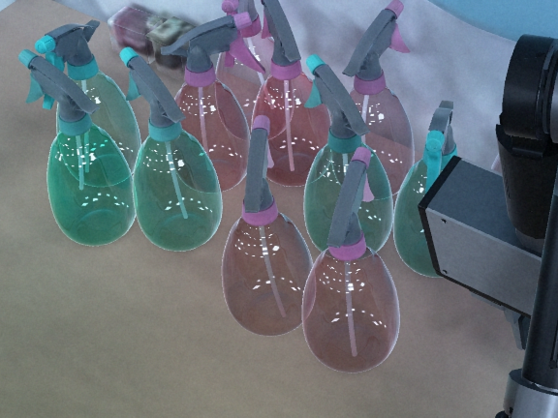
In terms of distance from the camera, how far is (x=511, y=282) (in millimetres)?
732

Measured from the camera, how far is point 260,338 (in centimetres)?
110.5

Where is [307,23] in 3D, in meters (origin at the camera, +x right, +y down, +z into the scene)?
(0.030, -0.198, 1.269)

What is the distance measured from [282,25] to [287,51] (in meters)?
0.027

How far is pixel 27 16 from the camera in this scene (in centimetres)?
152.7

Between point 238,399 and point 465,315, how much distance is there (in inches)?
8.88

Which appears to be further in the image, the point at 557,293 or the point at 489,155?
the point at 489,155

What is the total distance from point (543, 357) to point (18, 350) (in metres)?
0.654

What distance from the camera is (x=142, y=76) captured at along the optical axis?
1.090m

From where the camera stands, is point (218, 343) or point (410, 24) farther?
point (410, 24)

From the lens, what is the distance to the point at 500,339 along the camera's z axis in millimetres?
1082

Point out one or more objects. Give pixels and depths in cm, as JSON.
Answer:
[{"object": "green bottle", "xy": [182, 198], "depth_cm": 113.6}]

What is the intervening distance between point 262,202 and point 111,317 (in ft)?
0.717

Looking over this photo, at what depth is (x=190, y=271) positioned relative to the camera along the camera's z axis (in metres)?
1.175

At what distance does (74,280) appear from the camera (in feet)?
3.867

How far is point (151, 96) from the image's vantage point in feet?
3.594

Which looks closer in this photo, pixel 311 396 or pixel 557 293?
pixel 557 293

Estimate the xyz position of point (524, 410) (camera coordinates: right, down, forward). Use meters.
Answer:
(0.121, 0.100, 0.586)
